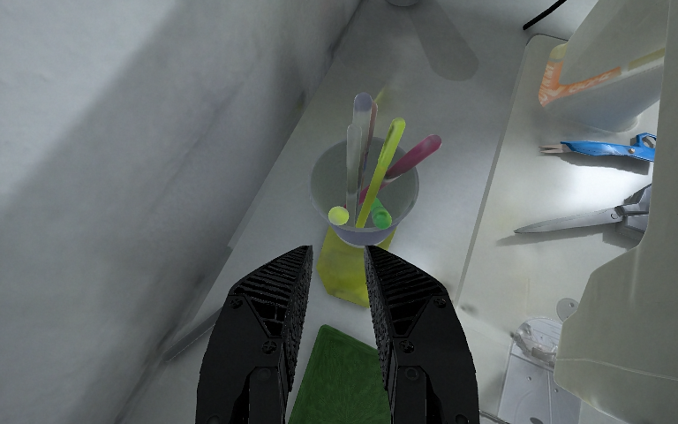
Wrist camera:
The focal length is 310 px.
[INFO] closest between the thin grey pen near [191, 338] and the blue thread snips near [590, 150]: the thin grey pen
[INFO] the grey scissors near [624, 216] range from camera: 31.1 cm
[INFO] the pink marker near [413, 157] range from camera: 22.0 cm
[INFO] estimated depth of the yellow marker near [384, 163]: 23.3 cm
